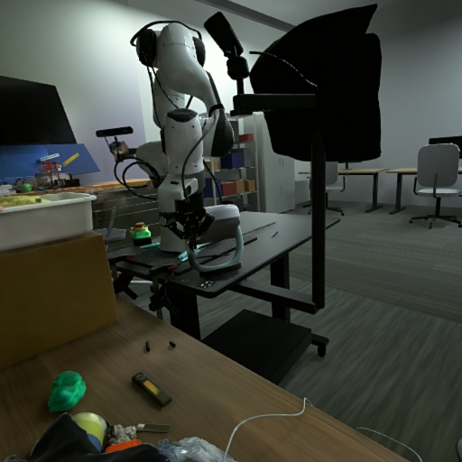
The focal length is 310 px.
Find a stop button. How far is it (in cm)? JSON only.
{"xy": [136, 235], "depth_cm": 131.1}
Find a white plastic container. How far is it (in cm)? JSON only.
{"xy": [39, 226], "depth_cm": 70.4}
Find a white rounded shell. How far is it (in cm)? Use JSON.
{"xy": [224, 213], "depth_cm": 88.5}
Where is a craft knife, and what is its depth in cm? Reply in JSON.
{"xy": [163, 399], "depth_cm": 55.7}
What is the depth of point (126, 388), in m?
0.61
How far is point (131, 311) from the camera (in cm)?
92.2
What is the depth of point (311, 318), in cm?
212.8
